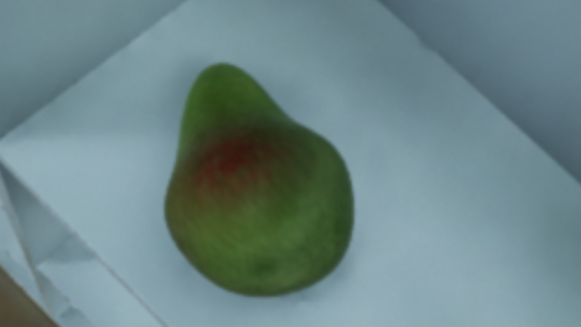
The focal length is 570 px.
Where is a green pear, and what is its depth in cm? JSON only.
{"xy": [276, 195], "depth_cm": 17.3}
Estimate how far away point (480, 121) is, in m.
0.284
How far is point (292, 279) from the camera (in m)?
0.182
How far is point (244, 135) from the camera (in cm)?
18.3
